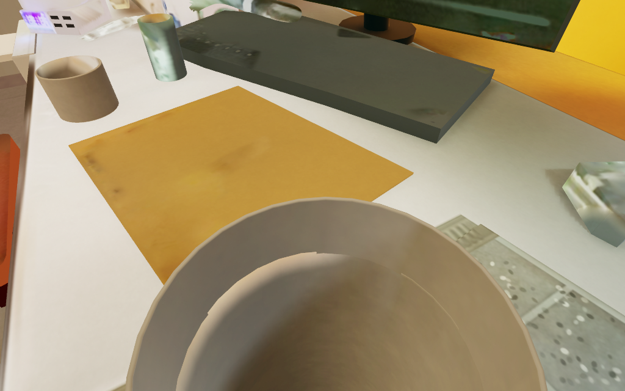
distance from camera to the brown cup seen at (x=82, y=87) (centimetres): 32
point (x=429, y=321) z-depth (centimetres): 8
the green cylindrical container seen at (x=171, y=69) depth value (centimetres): 40
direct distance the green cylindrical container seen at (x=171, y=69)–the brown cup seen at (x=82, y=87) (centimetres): 10
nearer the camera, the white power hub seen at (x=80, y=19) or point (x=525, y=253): point (x=525, y=253)
